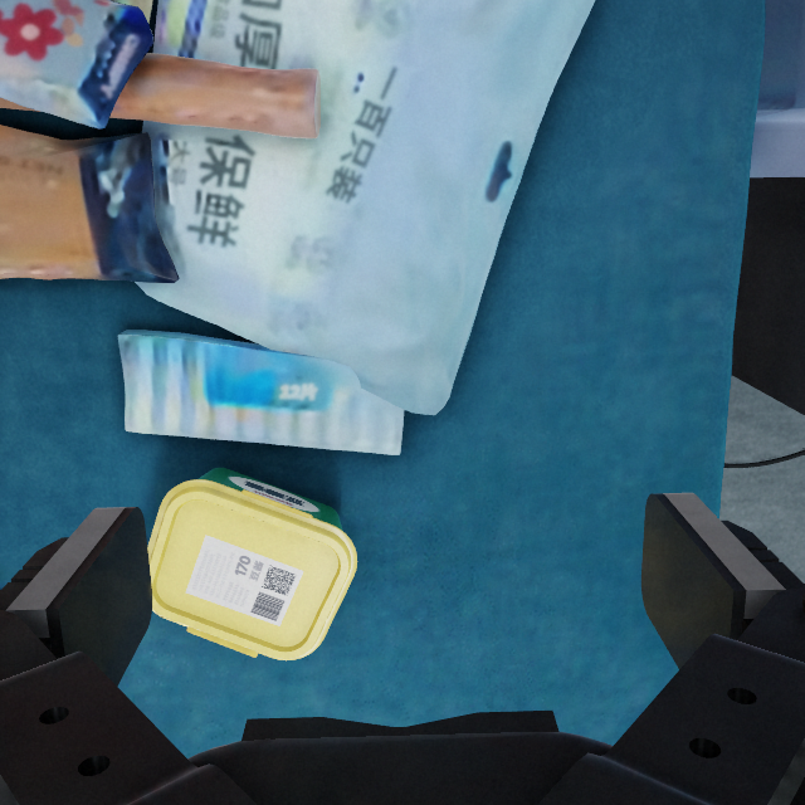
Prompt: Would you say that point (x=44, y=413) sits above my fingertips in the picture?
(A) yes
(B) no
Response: A

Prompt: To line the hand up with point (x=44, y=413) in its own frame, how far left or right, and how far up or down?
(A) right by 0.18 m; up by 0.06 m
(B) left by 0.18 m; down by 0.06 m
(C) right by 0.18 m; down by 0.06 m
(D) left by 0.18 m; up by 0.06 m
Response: B

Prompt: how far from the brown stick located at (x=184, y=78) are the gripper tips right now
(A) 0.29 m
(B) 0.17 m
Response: A

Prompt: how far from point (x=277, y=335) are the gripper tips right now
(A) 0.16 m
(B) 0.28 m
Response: B

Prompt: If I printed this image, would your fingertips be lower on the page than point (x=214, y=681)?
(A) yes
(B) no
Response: B

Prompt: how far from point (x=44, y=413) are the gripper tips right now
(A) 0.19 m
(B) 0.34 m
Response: B

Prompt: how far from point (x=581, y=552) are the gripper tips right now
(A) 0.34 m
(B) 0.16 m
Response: A

